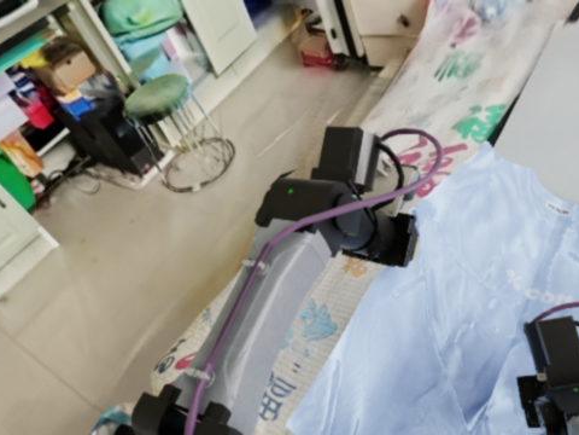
Prompt: Tell me the distance between the camera and point (489, 402). Give it in inches.
Response: 29.4 in

Prompt: What's the depth to point (103, 428), in inches?
Response: 48.3 in

Prompt: Depth check: is the round stool near (159, 93) in front of point (328, 15) from the camera's point of view?
Response: yes

Prompt: Quick one: point (168, 90) or point (367, 243), which is farther out from the camera?
Response: point (168, 90)

